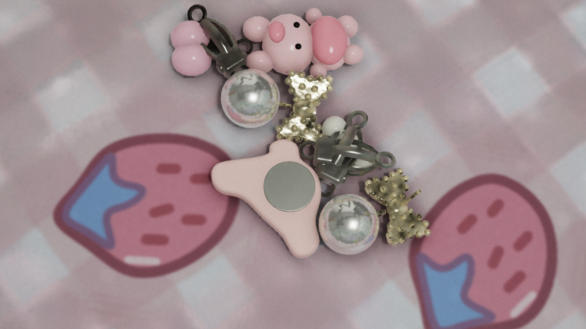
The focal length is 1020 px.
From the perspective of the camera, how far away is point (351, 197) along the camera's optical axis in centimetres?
19.2

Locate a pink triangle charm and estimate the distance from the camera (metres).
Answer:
(265, 176), 0.198 metres

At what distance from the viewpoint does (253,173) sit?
7.79 inches

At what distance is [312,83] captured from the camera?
0.660 feet

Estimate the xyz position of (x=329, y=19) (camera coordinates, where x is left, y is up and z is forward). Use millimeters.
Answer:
(-7, 29, 206)

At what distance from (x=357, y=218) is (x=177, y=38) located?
51 millimetres

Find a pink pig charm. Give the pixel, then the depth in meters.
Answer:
[281, 36], 0.202 meters

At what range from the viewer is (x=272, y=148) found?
0.200 metres

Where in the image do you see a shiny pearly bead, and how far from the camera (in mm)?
(351, 230), 189 mm

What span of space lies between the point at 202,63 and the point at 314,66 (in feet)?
0.073

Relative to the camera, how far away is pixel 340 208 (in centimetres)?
19.0

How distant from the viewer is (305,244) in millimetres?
194

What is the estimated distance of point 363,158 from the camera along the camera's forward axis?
0.198 m

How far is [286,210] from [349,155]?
0.016 meters

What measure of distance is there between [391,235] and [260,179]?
0.027m

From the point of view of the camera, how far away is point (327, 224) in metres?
0.191

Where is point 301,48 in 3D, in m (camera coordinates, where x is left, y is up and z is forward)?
(-0.002, 0.023, 0.203)
